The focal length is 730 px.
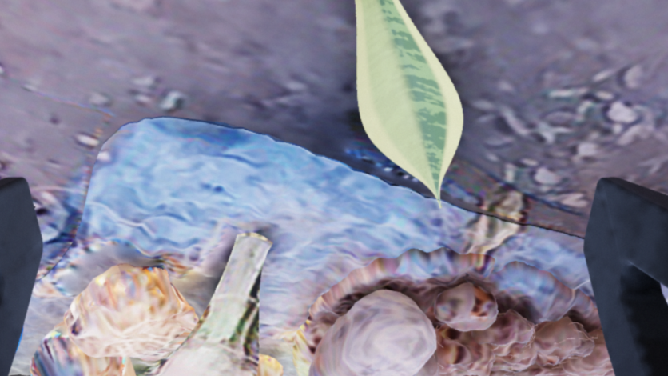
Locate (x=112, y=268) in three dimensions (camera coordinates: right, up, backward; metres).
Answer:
(-0.108, -0.039, -0.356)

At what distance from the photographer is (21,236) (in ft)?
0.367

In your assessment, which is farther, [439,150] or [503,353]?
[503,353]

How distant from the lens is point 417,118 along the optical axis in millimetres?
280

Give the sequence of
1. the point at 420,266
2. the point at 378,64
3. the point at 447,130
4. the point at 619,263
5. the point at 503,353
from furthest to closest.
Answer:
the point at 503,353
the point at 420,266
the point at 447,130
the point at 378,64
the point at 619,263

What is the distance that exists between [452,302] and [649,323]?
262 millimetres

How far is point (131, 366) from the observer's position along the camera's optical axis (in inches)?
16.91

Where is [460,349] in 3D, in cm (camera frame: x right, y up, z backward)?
(6.5, -8.3, -38.0)

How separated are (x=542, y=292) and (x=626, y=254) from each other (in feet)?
0.930

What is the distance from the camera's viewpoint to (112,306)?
0.345 metres

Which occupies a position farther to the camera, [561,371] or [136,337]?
[561,371]

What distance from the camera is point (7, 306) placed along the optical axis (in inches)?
4.21

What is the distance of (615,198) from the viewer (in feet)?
0.352

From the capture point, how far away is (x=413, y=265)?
36.2 centimetres

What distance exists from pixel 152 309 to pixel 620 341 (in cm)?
27.8

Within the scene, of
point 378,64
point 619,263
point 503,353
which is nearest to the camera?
point 619,263

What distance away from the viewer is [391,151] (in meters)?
0.286

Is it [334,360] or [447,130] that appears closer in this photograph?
[447,130]

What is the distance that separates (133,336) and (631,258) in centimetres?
30.7

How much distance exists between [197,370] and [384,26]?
0.249 m

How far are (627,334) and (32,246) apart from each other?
91mm

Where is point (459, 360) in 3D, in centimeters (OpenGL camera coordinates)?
(6.4, -8.8, -37.9)

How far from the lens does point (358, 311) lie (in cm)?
37.0
